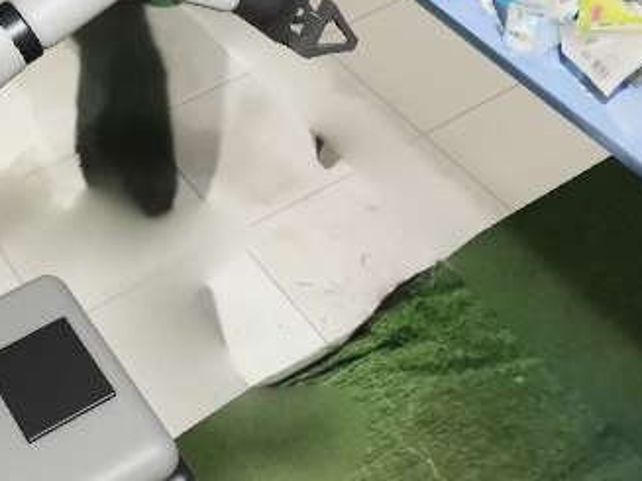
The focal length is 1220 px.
**Question:** So which is further, the lime green white packet at (627, 18) or the surface at (63, 409)? Reply in plain English.
**Answer:** The surface at (63, 409) is further away.

**Question:** From the camera's point of view, which is nearer: the surface at (0, 401) or the surface at (623, 0)? Reply in plain English.
**Answer:** The surface at (623, 0) sits closer.

**Question:** Depth reading at the surface at (116, 399)? (Unit: metres) Roughly is fine. Reply in plain English.
**Answer:** 1.9 meters from the camera.

**Question:** Tell me the distance between the camera and the surface at (578, 50). (Unit: metres) Roughly is fine. Reply in plain English.
**Answer:** About 1.4 meters.

**Question:** Camera distance of the surface at (107, 405)? (Unit: metres) Roughly is fine. Reply in plain English.
**Answer:** Close to 1.9 meters.

**Question:** What is the distance between the camera and the surface at (97, 344)? (Unit: metres) Roughly is fine. Reply in plain English.
**Answer:** Maybe 2.0 meters.

